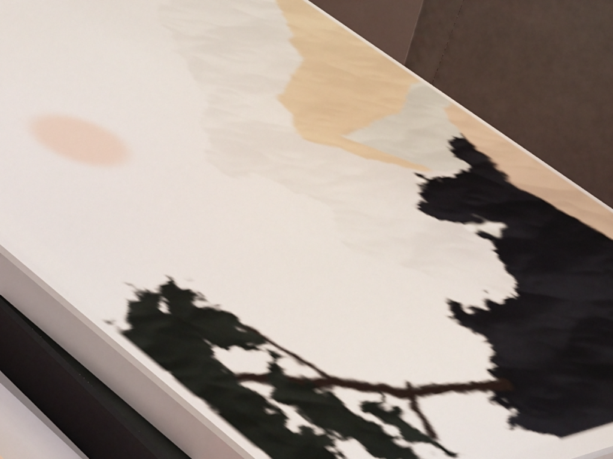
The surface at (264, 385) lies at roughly 52.7 centimeters from the camera.
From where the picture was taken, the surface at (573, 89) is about 106.8 centimeters away.
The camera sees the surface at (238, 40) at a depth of 69.7 centimeters.
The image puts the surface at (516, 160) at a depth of 68.8 centimeters.
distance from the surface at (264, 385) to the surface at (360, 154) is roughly 14.0 centimeters
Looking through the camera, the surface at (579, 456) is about 54.7 centimeters away.
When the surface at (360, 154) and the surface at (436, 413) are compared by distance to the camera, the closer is the surface at (436, 413).
